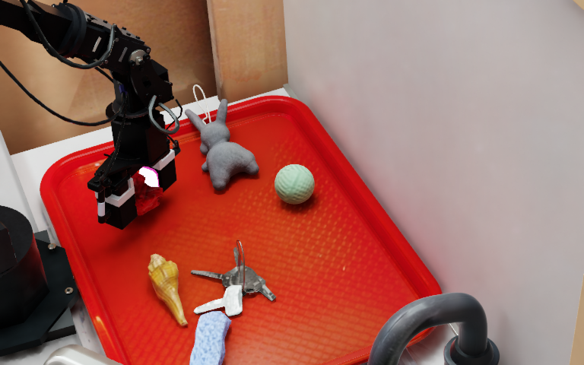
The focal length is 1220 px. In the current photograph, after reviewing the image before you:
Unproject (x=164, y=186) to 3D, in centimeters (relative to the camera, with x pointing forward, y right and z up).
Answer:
(125.1, -13.1, -0.4)

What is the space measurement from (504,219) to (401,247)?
0.228 metres

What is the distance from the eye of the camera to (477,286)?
41.95 inches

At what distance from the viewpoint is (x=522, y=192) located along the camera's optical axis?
0.925m

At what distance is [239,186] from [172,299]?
0.184 meters

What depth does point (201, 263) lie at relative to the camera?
121.2cm

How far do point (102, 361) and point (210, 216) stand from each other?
0.596m

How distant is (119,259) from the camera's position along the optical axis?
1222 millimetres

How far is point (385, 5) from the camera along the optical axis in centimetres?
107.5

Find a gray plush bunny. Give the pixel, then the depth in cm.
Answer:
(239, 160), 129.2 cm

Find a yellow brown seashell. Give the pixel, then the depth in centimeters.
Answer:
[169, 271], 116.8 centimeters

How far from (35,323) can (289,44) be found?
444mm

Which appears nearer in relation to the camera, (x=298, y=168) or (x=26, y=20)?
(x=26, y=20)

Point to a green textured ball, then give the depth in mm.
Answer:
(295, 190), 1242 mm

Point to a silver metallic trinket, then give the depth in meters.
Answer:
(237, 276), 1.191 meters

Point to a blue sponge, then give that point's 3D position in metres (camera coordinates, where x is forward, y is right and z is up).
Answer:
(215, 336), at (1.107, -0.069, -0.140)

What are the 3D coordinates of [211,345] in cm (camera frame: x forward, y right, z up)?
(110.0, -7.3, -14.7)

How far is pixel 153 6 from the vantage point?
4.472 feet

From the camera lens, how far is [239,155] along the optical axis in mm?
1293

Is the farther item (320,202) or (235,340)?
(320,202)

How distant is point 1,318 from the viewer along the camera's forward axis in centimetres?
112.7

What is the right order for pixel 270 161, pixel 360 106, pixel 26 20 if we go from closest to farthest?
pixel 26 20
pixel 360 106
pixel 270 161
